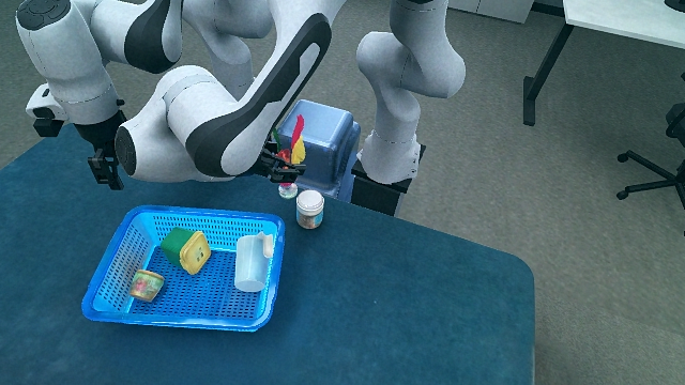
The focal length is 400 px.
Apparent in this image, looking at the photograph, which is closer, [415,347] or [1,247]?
[415,347]

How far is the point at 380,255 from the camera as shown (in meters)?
0.986

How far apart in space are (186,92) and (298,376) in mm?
569

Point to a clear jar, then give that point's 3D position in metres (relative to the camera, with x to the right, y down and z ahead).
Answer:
[308, 224], at (-0.084, 0.079, 0.999)

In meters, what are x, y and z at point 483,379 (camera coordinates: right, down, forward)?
(0.285, 0.379, 0.810)

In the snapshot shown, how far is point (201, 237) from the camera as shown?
0.879m

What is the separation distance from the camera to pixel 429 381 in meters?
0.798

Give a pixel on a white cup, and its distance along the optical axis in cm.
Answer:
(252, 252), 86.6 cm

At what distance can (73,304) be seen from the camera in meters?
0.839

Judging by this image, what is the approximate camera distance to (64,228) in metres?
0.960

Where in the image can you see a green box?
(180,236)

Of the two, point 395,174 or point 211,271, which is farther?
point 395,174

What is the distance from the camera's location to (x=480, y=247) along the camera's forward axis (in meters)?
1.027

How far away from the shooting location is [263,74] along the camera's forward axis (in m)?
0.505

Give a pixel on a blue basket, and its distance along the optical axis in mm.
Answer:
[272,222], 902 mm

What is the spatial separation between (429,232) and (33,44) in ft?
2.874

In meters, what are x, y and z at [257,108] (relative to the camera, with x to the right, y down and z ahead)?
(-0.107, -0.106, 0.504)

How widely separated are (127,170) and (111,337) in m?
0.440

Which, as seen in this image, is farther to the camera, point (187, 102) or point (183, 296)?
point (183, 296)

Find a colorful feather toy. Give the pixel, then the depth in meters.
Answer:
(300, 153), 0.770 meters

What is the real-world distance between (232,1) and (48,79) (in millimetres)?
493

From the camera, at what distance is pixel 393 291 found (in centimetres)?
92.3
